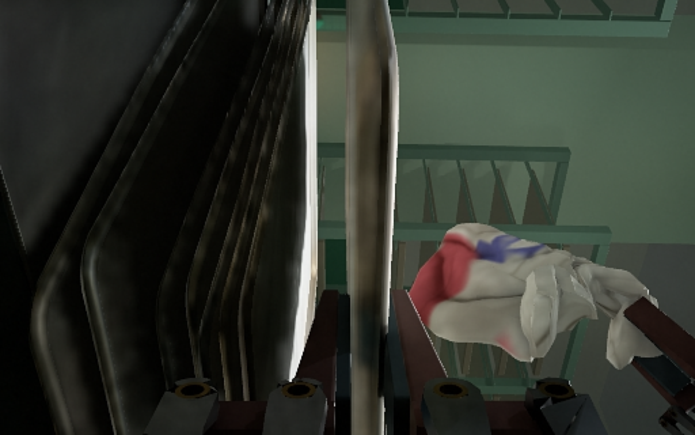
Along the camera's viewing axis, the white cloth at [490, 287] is 0.53 meters out.
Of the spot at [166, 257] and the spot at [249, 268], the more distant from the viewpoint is the spot at [166, 257].
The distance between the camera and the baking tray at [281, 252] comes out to 0.42 meters.
